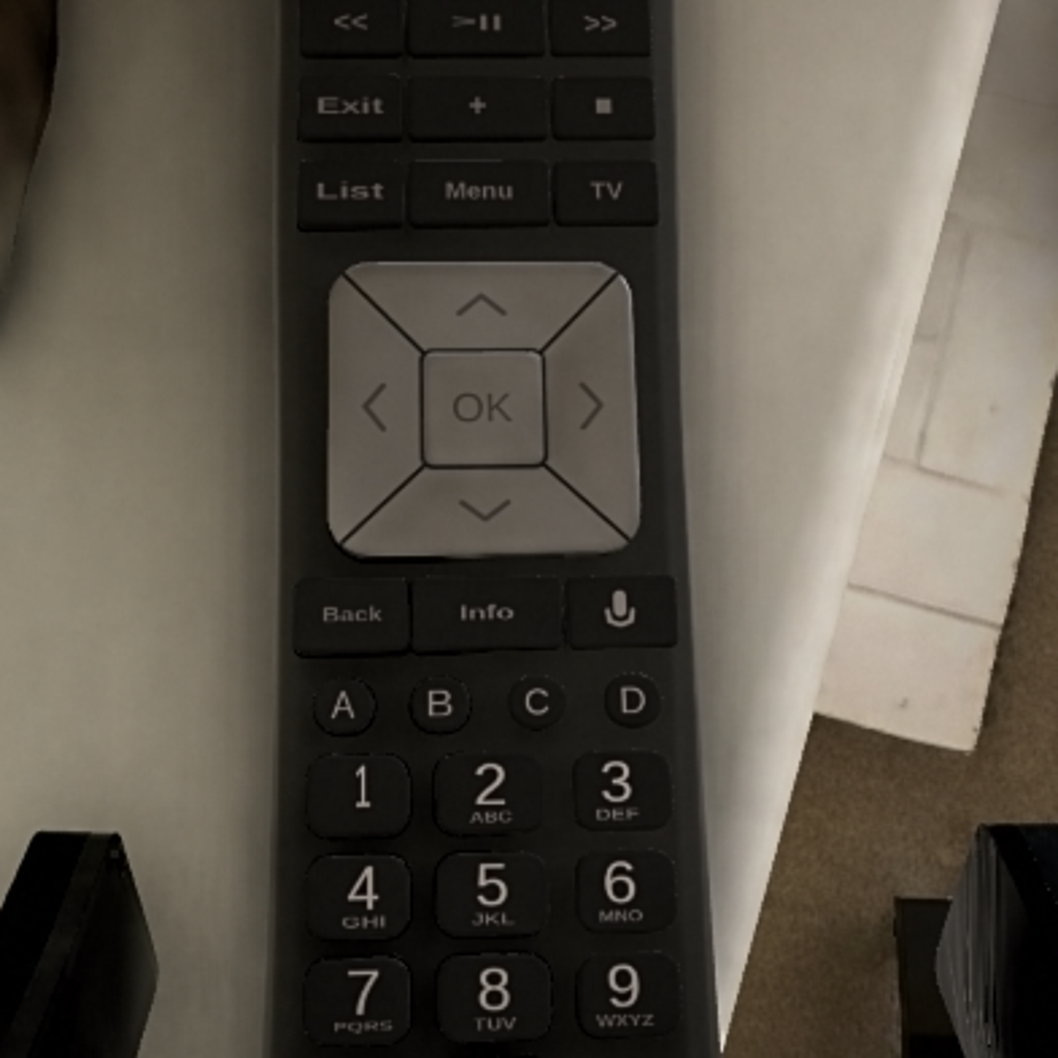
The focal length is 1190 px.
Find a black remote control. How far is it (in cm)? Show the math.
Pixel: (438, 176)
Edges: (275, 584), (692, 584)
Size in pixels = 692 - 275 = 417 px
Actual size ≈ 4.4 cm
Distance = focal length * actual size / size in pixels = 1190 * 4.4 / 417 = 12.6 cm
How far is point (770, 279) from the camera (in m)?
0.16
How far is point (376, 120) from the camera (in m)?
0.13
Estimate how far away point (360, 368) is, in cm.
12.7
